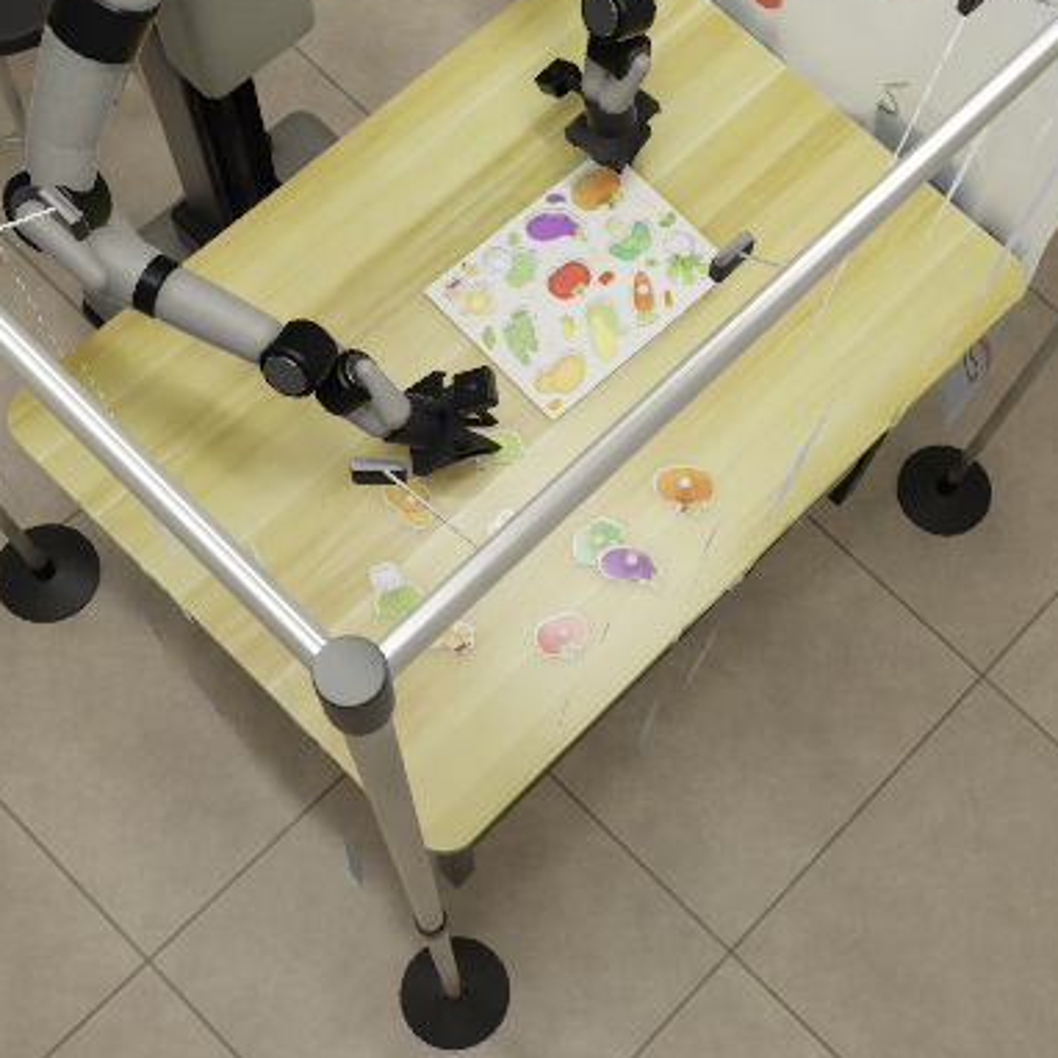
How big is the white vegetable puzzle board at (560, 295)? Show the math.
True size ≈ 29.6 cm
Endpoints: (487, 357), (667, 205)
Apparent size = √((667 − 487)² + (357 − 205)²) = 236 px
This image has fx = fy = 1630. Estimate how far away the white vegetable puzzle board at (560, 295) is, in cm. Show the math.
Depth = focal length × true size ÷ apparent size = 1630 × 29.6 ÷ 236 = 204.4 cm
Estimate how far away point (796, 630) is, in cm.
260.9
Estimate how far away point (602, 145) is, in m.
1.881
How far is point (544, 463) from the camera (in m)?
1.863
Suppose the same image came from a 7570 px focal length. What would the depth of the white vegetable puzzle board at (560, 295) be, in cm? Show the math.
Depth = focal length × true size ÷ apparent size = 7570 × 29.6 ÷ 236 = 949.5 cm
